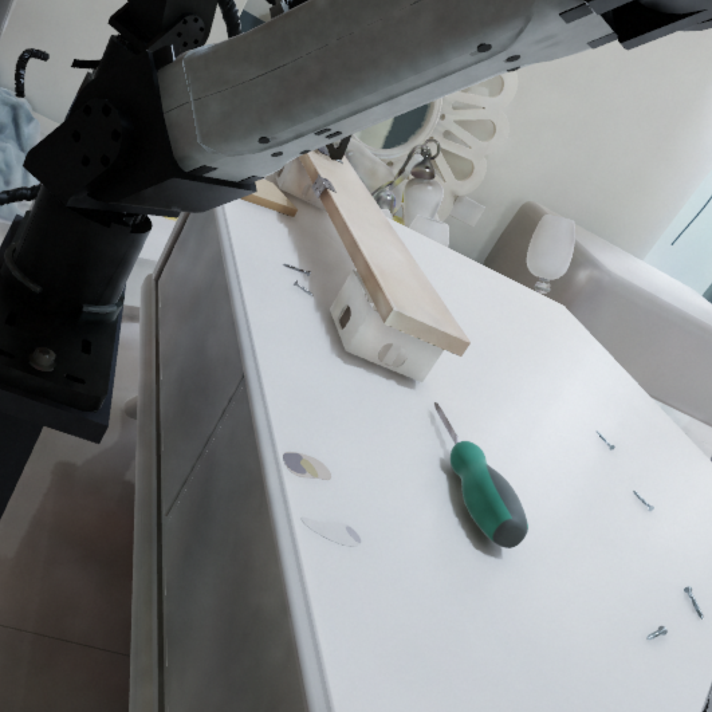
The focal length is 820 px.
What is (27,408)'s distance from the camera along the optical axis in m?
0.387

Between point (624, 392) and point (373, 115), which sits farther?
point (624, 392)

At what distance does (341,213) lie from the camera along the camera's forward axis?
845mm

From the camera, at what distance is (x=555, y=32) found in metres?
0.314

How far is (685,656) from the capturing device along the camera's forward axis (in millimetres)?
564

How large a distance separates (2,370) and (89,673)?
0.558m

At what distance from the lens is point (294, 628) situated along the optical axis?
0.388 metres

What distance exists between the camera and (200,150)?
1.236 feet

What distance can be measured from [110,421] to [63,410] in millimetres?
855

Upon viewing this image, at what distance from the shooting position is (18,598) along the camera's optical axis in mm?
856

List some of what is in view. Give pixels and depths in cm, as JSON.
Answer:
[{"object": "long light wooden plank", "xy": [347, 204], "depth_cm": 89.6}, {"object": "green screwdriver", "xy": [487, 511], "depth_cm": 54.1}]

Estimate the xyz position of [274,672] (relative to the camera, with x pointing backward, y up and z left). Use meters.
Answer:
(-0.445, -0.174, 0.045)

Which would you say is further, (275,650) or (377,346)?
(377,346)

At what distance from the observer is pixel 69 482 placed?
3.452ft

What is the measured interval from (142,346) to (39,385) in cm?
67.3

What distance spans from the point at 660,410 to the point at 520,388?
354 millimetres

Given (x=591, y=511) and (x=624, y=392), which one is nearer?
(x=591, y=511)

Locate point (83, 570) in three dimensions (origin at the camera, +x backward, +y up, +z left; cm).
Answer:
(-93.8, -25.0, 31.7)
